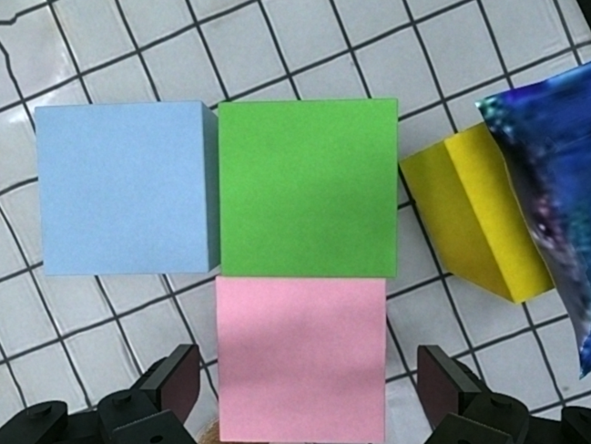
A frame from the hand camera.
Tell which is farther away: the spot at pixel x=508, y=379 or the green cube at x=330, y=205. the spot at pixel x=508, y=379
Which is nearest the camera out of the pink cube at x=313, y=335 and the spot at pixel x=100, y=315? the pink cube at x=313, y=335
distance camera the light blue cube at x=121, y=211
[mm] 144 mm
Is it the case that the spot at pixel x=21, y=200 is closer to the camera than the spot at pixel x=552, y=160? no
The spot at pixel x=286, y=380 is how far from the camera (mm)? 144 mm
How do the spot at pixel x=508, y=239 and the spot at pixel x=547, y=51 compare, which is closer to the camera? the spot at pixel x=508, y=239
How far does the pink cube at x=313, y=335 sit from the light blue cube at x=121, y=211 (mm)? 93 mm
